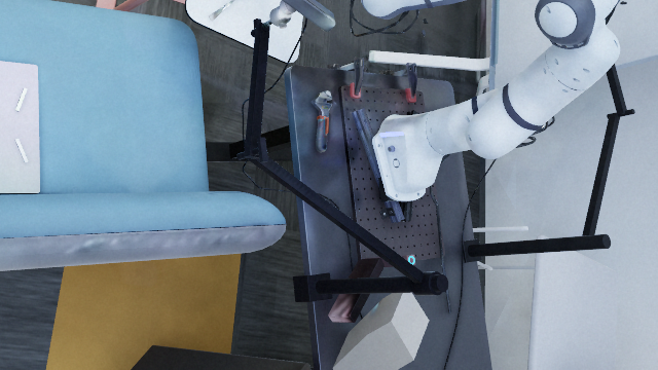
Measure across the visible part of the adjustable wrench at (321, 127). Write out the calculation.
Physical size ~ 14.9 cm
Opposite edges: (321, 92), (321, 151)
Size in pixels = 151 - 92 = 59 px
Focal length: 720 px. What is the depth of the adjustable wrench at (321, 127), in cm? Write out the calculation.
Depth = focal length * physical size / size in pixels = 720 * 14.9 / 59 = 181.8 cm
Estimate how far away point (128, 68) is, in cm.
185.2
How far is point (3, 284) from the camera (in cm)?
200.9
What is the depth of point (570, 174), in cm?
296.1
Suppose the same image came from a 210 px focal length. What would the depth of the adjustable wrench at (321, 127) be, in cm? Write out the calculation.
Depth = focal length * physical size / size in pixels = 210 * 14.9 / 59 = 53.0 cm
